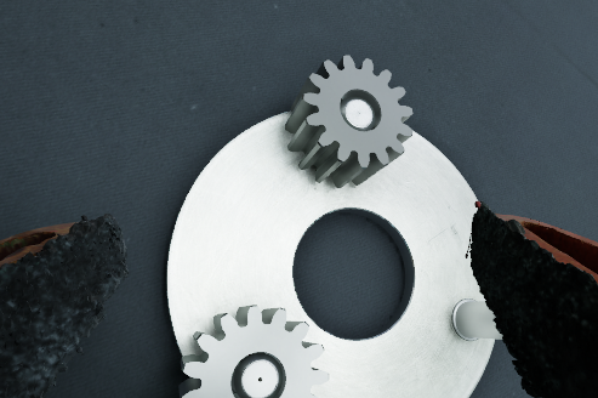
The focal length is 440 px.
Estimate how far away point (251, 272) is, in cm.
15.5
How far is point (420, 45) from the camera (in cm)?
21.2
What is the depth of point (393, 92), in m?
0.159
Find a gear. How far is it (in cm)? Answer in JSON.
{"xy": [329, 84], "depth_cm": 15.0}
